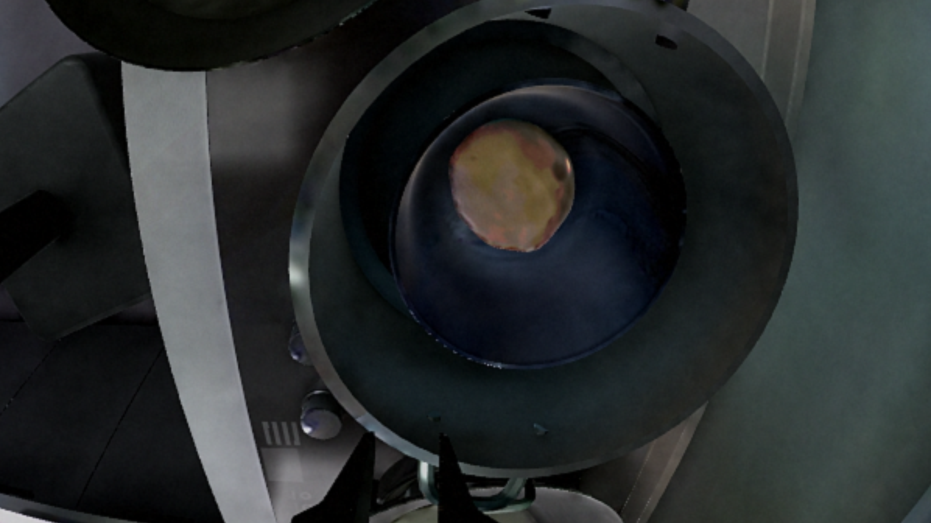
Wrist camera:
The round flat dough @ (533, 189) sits 21.3 centimeters from the gripper's fingertips.
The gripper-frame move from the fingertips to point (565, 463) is 7.9 centimeters right, 12.1 centimeters down and 9.1 centimeters forward.
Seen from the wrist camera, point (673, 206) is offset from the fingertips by 14.3 centimeters right.
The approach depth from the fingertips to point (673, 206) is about 16.0 centimeters.
